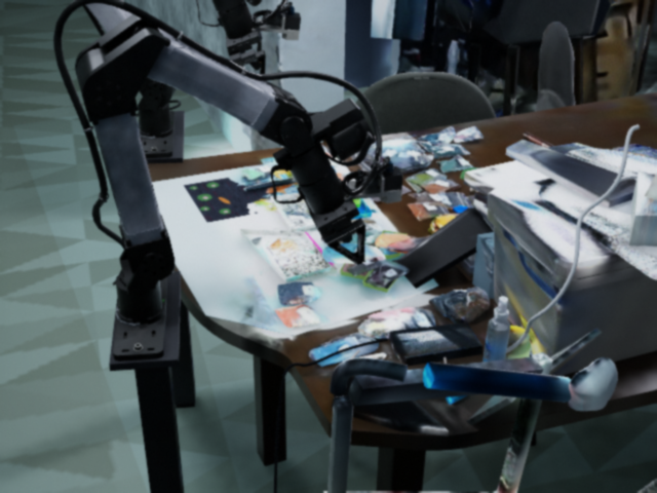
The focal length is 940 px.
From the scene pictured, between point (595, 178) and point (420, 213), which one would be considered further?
point (420, 213)

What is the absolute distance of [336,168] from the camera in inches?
72.10

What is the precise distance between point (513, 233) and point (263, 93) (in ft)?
1.273

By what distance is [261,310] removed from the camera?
4.677ft

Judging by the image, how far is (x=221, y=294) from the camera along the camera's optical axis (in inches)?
57.45

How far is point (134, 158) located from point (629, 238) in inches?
25.63

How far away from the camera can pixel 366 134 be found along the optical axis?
4.321ft

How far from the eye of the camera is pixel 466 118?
2.220m

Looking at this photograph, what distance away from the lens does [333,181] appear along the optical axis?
135.0 centimetres

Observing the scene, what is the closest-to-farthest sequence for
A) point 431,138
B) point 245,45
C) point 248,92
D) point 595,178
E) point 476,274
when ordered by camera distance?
point 248,92
point 595,178
point 476,274
point 245,45
point 431,138

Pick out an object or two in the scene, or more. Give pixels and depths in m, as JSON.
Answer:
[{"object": "black power bank", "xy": [426, 343], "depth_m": 1.346}, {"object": "clear spray bottle", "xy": [501, 333], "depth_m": 1.267}, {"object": "black slab", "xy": [424, 257], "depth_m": 1.517}]

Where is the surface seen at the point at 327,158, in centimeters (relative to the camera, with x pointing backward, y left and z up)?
(-134.6, 0.1, 12.5)

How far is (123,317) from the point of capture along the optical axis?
136.2 cm

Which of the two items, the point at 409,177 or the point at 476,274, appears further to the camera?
the point at 409,177

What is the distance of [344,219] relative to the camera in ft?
4.432

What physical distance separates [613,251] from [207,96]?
0.557 metres

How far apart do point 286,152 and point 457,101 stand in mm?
975

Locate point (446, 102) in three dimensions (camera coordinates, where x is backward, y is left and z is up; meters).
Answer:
(-2.207, -0.275, 0.338)
